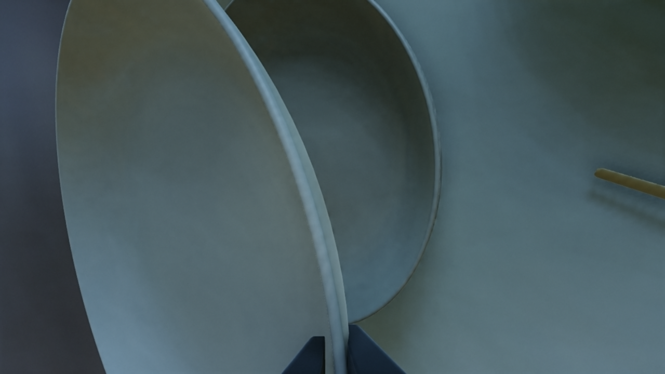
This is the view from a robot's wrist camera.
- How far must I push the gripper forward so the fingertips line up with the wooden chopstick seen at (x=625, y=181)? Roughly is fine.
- Looks like 5 centimeters.
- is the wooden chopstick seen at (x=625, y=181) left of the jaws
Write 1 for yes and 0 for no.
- 0
